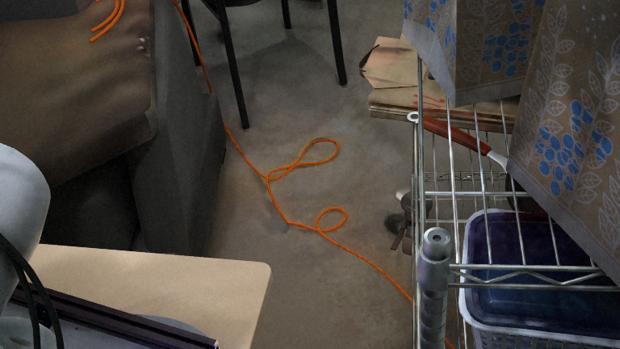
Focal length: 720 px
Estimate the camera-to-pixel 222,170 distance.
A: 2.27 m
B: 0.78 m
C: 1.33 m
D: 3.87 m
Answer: A
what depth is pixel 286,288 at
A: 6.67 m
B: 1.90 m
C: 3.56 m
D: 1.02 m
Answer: B
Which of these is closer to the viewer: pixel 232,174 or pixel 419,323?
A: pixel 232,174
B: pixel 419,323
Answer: B
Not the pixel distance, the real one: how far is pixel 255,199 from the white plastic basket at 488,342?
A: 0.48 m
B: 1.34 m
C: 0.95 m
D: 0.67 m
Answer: B
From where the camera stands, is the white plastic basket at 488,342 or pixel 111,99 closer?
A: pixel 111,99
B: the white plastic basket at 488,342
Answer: B
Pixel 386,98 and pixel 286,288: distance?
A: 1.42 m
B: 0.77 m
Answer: B
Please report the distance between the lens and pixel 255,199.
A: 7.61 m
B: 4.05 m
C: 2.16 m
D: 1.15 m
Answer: C
